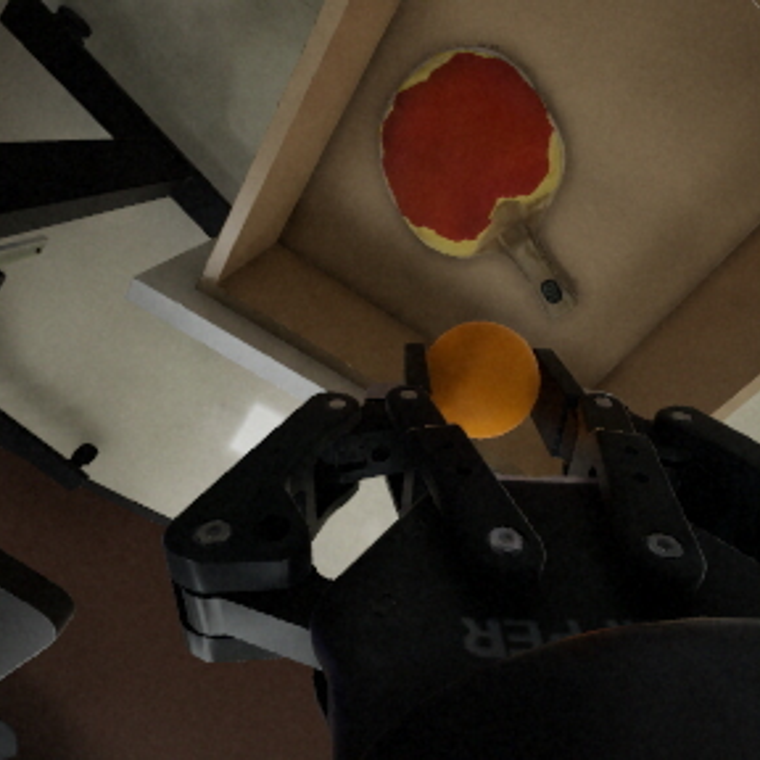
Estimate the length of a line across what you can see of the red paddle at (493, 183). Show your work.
True size: about 15.3 cm
Edges: (390, 193), (561, 177)
Apparent size = sqrt((561 - 390)^2 + (193 - 177)^2) = 172 px
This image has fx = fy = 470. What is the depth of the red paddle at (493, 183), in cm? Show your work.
Depth = focal length * true size / apparent size = 470 * 15.3 / 172 = 41.8 cm
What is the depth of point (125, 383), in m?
1.151
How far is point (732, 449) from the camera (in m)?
0.109
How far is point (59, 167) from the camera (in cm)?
56.6
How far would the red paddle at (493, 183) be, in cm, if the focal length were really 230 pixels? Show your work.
Depth = focal length * true size / apparent size = 230 * 15.3 / 172 = 20.5 cm
